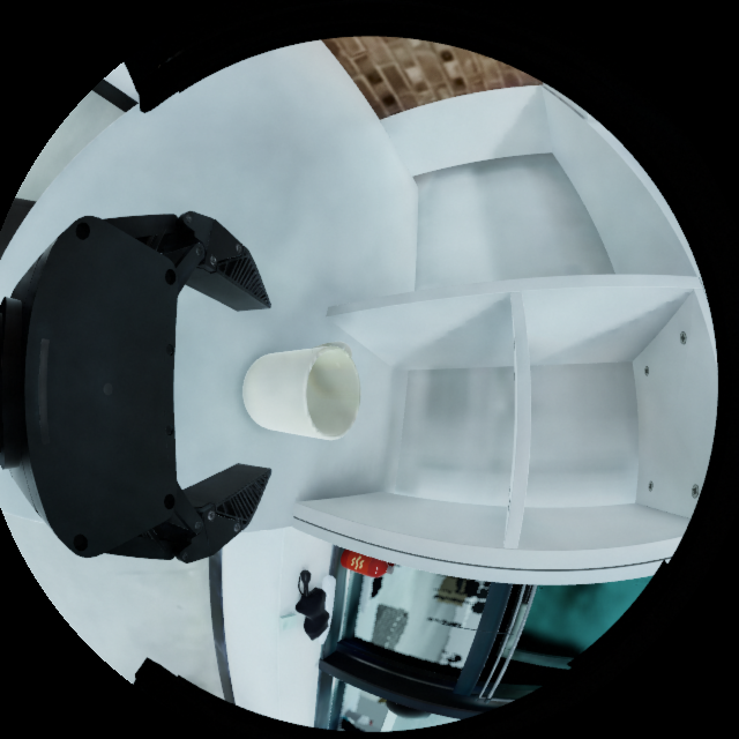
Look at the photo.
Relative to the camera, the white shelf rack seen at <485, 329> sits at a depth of 345 millimetres.
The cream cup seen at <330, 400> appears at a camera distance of 284 millimetres.
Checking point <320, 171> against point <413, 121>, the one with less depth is point <320, 171>.
